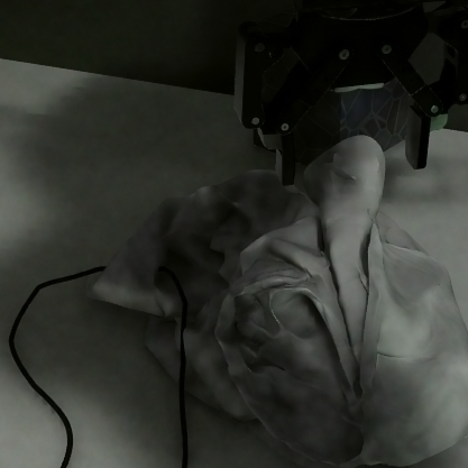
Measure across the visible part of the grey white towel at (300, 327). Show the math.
Actual size ≈ 20.2 cm
Edges: (168, 373), (450, 276)
Apparent size = √((450 − 168)² + (373 − 276)²) = 298 px
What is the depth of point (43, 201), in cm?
88.2
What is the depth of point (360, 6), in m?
0.476
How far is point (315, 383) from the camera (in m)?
0.614
